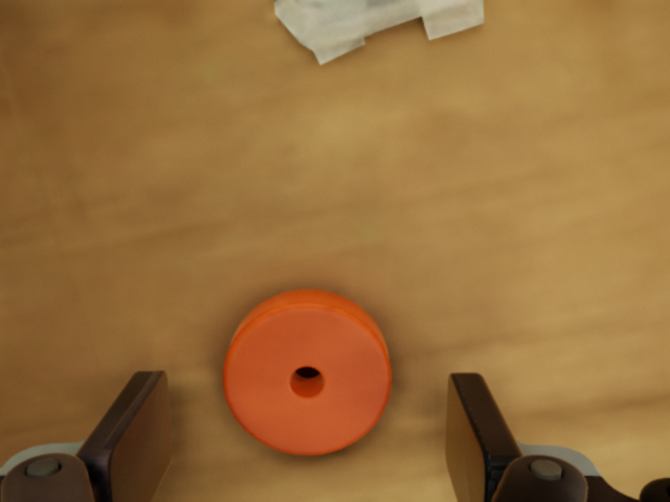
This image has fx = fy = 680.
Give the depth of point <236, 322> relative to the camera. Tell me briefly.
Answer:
Point <236, 322> appears at a camera distance of 154 mm.
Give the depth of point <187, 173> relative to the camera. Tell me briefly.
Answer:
Point <187, 173> appears at a camera distance of 145 mm.
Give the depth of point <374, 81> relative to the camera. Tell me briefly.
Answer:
Point <374, 81> appears at a camera distance of 140 mm.
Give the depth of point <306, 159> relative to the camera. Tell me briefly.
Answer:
Point <306, 159> appears at a camera distance of 145 mm.
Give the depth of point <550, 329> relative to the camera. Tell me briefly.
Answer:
Point <550, 329> appears at a camera distance of 155 mm.
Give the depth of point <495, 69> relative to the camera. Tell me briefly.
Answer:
Point <495, 69> appears at a camera distance of 140 mm.
